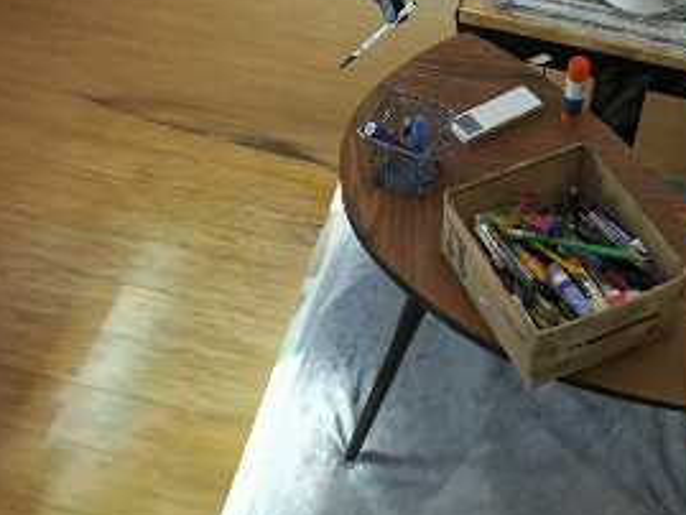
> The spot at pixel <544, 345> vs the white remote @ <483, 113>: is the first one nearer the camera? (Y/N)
Y
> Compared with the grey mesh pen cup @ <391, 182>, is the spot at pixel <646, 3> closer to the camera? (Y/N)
N
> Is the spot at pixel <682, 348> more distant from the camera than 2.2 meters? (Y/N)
N
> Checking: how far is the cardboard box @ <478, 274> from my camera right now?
1.35 meters
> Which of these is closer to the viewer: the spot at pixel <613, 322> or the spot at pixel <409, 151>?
the spot at pixel <613, 322>
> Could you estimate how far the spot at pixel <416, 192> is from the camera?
1.50 meters
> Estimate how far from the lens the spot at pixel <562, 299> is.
1.37 meters
